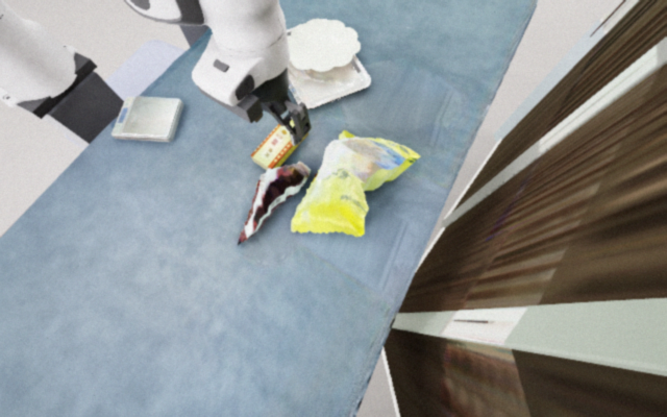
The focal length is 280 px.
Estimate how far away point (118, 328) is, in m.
0.469
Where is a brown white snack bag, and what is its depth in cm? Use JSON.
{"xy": [271, 198], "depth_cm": 50.9}
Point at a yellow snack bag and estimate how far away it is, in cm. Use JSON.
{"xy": [343, 185], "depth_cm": 47.6}
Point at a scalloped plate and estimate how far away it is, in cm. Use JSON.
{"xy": [322, 48], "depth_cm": 68.9}
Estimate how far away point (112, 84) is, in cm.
113.9
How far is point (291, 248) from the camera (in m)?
0.521
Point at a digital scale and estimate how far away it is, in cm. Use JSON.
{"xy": [142, 113], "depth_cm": 60.1}
